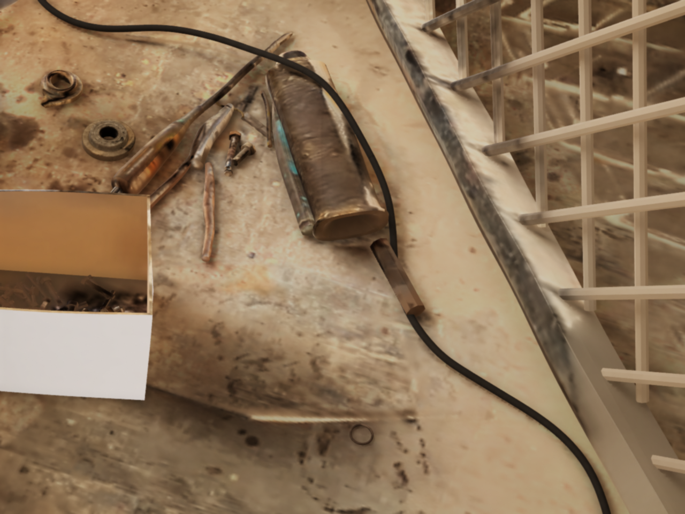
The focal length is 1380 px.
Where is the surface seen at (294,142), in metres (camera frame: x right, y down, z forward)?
(-0.053, -0.126, 1.514)

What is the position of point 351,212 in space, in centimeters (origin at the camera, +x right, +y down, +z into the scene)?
(0.9, -4.6, 144.8)

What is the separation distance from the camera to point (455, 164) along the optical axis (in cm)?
144.4

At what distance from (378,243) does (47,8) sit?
509mm

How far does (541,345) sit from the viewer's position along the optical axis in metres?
1.328

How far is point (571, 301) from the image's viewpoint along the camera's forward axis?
133.9cm

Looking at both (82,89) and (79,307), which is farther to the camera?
(82,89)

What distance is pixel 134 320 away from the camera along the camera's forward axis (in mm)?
1209

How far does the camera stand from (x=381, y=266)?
1.446m

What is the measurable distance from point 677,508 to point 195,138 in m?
0.657

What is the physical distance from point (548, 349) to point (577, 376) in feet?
0.150

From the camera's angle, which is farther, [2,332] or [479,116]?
[479,116]

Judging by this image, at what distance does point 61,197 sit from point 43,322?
0.454 feet

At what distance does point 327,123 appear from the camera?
1525mm

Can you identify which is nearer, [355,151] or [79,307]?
[79,307]

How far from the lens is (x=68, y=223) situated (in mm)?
1313

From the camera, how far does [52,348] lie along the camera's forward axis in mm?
1239
